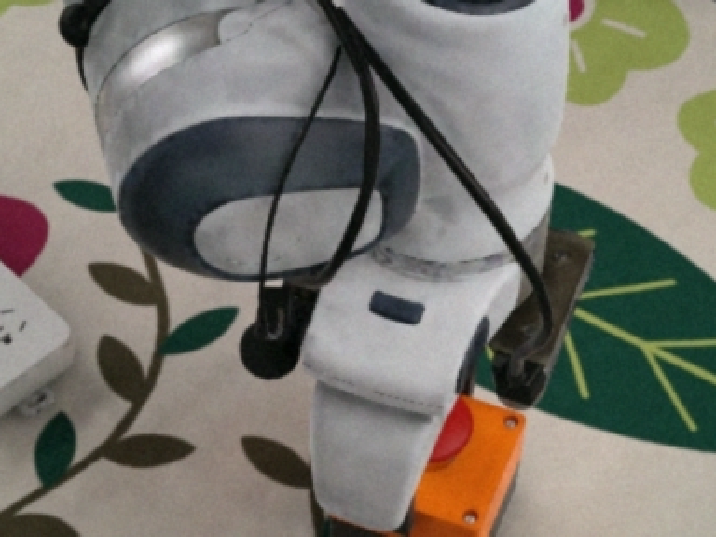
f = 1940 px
farther of the spot at <168, 422> and the spot at <495, 62>	the spot at <168, 422>
the spot at <79, 148>-the spot at <468, 442> closer to camera	the spot at <468, 442>
greater camera distance (the spot at <319, 200>, the spot at <664, 327>)	the spot at <664, 327>
